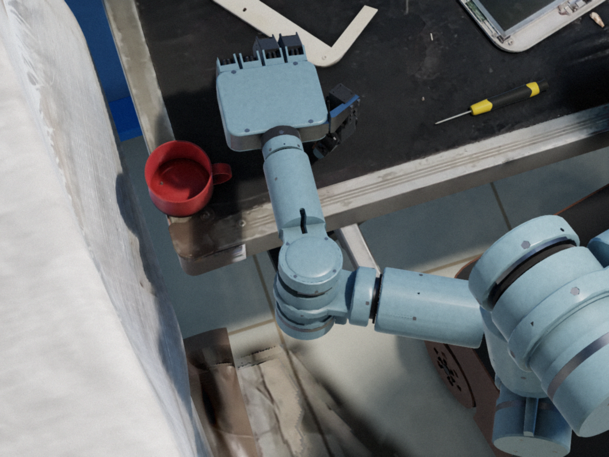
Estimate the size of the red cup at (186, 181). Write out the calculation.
Real size ≈ 8.6 cm
Edges: (152, 151), (209, 201)
Apparent size = √((209 − 152)² + (201 − 151)²) = 76 px
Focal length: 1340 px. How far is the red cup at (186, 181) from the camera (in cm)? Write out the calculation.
Depth = focal length × real size / apparent size = 1340 × 8.6 / 76 = 151.6 cm
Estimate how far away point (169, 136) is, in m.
1.55
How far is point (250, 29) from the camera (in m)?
1.60
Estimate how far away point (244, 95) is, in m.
1.41
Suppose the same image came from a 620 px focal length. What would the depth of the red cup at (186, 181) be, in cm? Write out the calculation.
Depth = focal length × real size / apparent size = 620 × 8.6 / 76 = 70.2 cm
